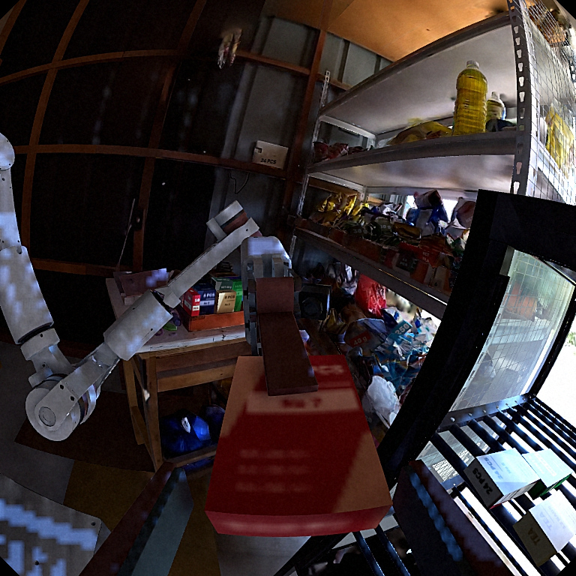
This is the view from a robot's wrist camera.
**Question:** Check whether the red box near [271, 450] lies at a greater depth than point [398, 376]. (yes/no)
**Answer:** No

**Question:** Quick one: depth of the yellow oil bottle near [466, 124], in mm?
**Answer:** Around 422 millimetres

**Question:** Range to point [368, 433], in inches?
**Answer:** Around 3.3 inches

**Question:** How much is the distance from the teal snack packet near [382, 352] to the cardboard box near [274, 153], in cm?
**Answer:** Around 114.9 centimetres

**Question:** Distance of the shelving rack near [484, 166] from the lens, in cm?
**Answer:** Around 51.2 centimetres

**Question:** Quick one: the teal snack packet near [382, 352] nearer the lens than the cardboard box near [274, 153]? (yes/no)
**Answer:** Yes

